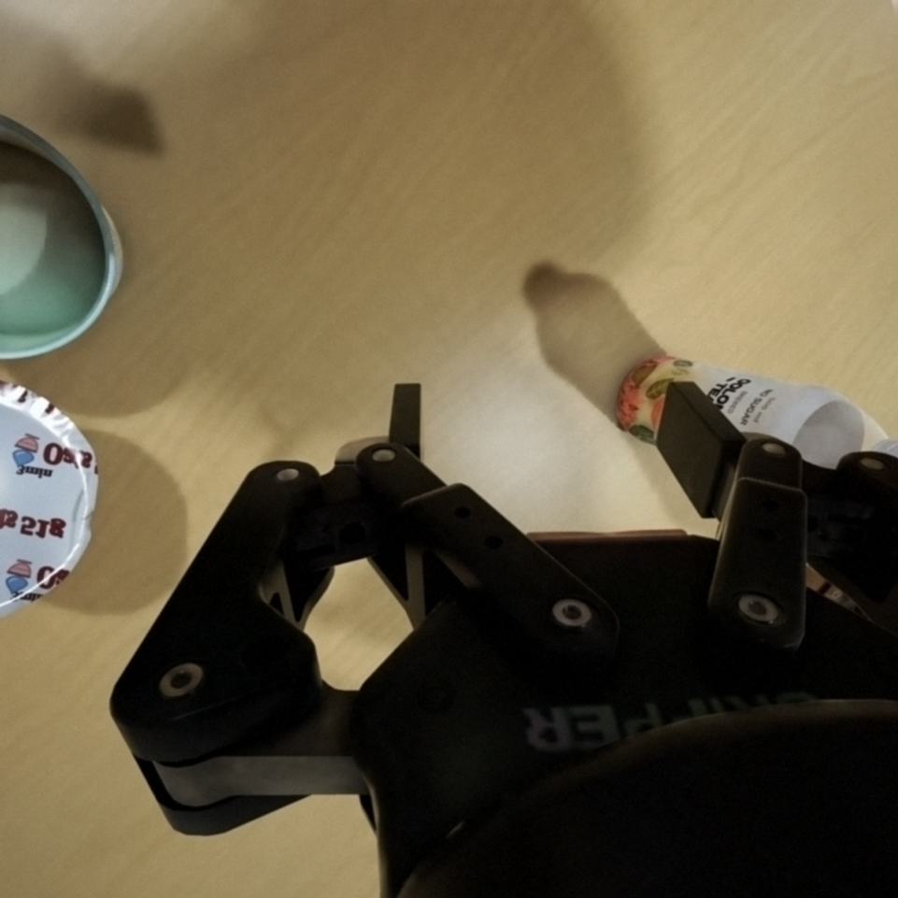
gripper pushed 60 cm where it points... still short of the spot at <711, 50>? (Y/N)
N.
gripper pushed 50 cm where it points... still short of the spot at <571, 116>? (Y/N)
N.
gripper pushed 71 cm where it points... still short of the spot at <765, 344>? (Y/N)
N.
